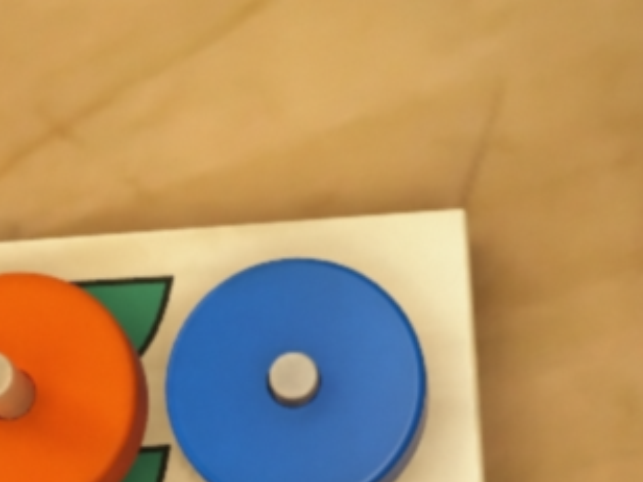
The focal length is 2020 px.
depth from camera for the blue ring @ [232, 399]
Report lengths in cm. Tell me briefly. The blue ring @ [232, 399] is at a depth of 28.0 centimetres.
How far does the camera sit from pixel [495, 449]? Report lengths in cm. Tell me briefly. Pixel [495, 449] lies at roughly 29.7 centimetres from the camera.
If I drew a straight line from pixel [445, 99] to the blue ring @ [232, 399], how long would it be? Report lengths in cm. Tell me briefly. The Euclidean distance from pixel [445, 99] to the blue ring @ [232, 399] measures 6.4 centimetres.
distance from camera to pixel [550, 268]? Report lengths in cm. Tell me briefly. From the lens, pixel [550, 268] is about 30.4 centimetres away.
